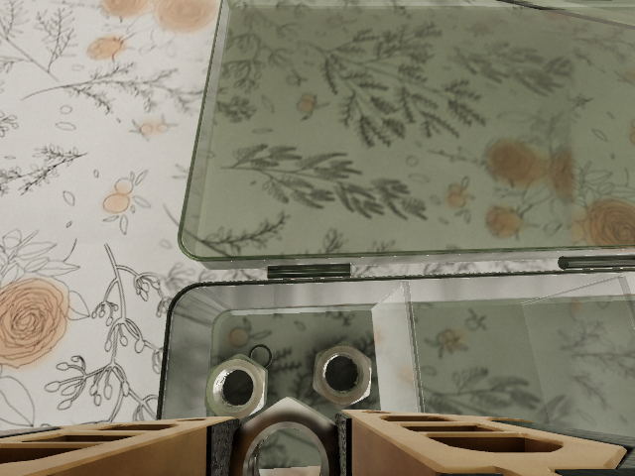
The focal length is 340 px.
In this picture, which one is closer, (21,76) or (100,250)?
(100,250)

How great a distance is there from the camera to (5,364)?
0.484 feet

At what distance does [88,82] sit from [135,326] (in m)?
0.15

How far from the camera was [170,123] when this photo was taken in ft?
0.63

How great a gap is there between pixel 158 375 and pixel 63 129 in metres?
0.14

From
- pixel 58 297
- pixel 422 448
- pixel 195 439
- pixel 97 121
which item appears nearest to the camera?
pixel 422 448

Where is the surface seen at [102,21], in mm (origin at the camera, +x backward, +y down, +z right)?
(-215, -137, -136)

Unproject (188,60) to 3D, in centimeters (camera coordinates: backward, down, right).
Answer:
(-20.7, -10.8, -7.9)

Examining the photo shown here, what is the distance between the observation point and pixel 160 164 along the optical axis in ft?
0.60

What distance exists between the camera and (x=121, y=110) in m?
0.19

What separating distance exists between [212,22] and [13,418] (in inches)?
9.22

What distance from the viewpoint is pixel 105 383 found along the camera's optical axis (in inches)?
5.77

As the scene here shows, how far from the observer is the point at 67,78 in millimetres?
199

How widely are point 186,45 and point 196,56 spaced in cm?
1.1

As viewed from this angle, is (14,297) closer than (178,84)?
Yes

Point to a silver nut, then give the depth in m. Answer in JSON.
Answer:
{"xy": [322, 429], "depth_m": 0.069}

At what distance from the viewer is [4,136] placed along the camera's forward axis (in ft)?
0.61

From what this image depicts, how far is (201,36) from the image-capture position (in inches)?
8.43
